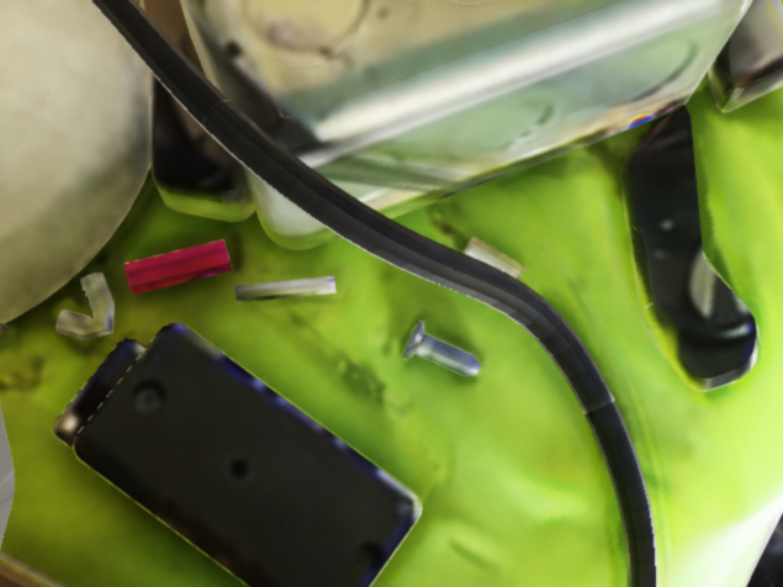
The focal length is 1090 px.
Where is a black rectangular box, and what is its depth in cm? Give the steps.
Pixel: (167, 429)
Edge pixels: (99, 366), (378, 574)
Apparent size = √((378 - 99)² + (574 - 366)²) = 348 px
Real size ≈ 6.3 cm
Depth = focal length × real size / apparent size = 1090 × 6.3 / 348 = 19.7 cm
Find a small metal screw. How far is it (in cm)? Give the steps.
Pixel: (440, 350)
Edge pixels: (408, 337), (477, 372)
Apparent size = √((477 - 408)² + (372 - 337)²) = 77 px
Real size ≈ 1.6 cm
Depth = focal length × real size / apparent size = 1090 × 1.6 / 77 = 22.6 cm
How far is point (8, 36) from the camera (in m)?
0.199
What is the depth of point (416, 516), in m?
0.196
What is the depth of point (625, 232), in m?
0.229
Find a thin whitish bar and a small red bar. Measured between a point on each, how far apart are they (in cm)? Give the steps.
Thin whitish bar: pixel (315, 289), depth ≈ 22.2 cm
Small red bar: pixel (192, 263), depth ≈ 21.8 cm
Offset in the image plane ≈ 2.5 cm
Depth offset = 22.2 - 21.8 = 0.4 cm
Total distance = √(offset in the image plane² + depth offset²) = √(2.5² + 0.4²) = 2.5 cm
